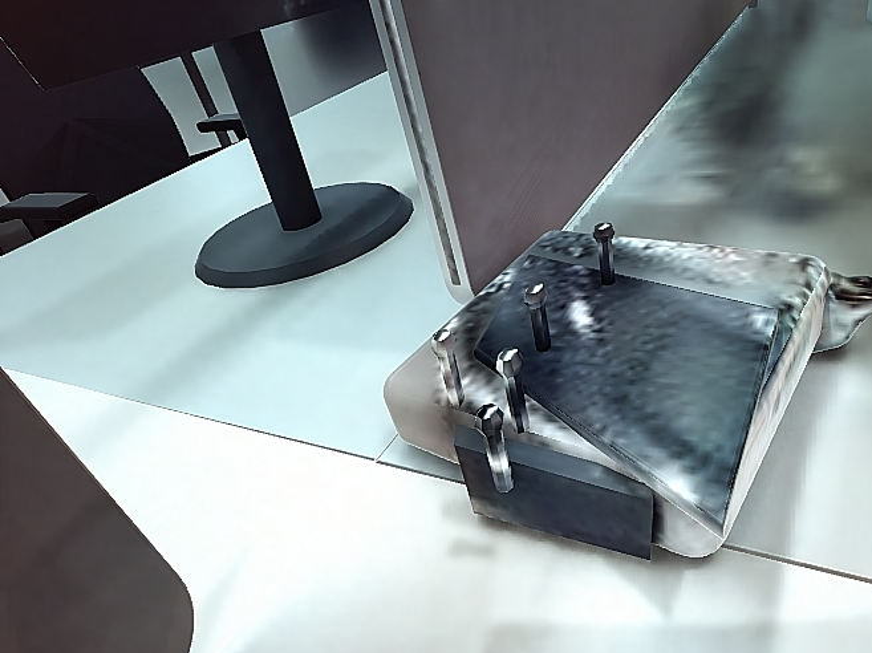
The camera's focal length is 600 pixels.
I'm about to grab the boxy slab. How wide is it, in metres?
0.14
